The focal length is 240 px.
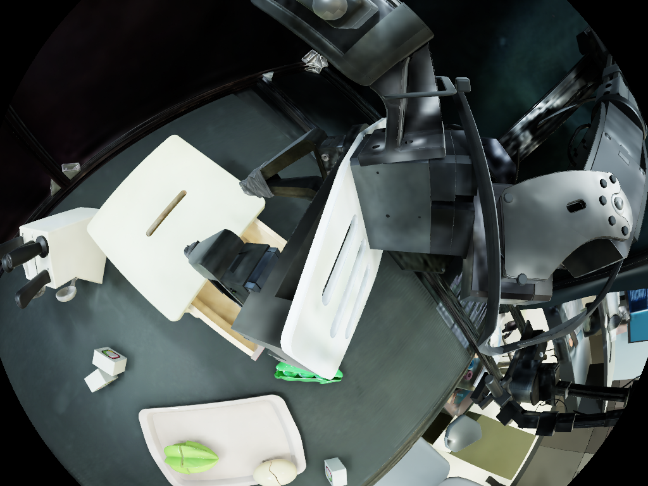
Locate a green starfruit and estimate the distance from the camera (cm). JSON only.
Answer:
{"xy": [175, 454], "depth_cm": 17.3}

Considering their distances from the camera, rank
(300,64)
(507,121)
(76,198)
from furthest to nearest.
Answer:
1. (300,64)
2. (507,121)
3. (76,198)

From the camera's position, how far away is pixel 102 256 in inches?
9.19

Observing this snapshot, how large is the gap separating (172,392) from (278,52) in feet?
2.10

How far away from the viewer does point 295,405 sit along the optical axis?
275mm

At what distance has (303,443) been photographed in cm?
25.8

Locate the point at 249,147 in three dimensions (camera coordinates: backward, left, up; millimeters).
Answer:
(-366, 126, 161)

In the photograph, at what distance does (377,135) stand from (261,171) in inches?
4.16

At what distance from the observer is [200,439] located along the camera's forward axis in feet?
0.71

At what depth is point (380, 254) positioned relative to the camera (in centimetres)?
12.9

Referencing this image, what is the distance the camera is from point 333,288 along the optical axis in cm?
7.5

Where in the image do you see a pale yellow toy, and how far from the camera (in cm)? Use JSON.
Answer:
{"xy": [288, 474], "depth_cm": 20.2}

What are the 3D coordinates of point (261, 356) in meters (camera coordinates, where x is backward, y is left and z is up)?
(-0.284, 0.083, -0.152)

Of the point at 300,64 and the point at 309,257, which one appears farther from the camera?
the point at 300,64

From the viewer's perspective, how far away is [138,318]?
9.59 inches

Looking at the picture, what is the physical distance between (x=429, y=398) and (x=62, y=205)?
0.74 meters

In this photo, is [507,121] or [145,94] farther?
[507,121]

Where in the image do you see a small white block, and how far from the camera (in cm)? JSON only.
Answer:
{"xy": [97, 376], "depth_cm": 16.8}

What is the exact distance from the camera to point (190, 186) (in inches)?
8.25

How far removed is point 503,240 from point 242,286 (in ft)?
0.29
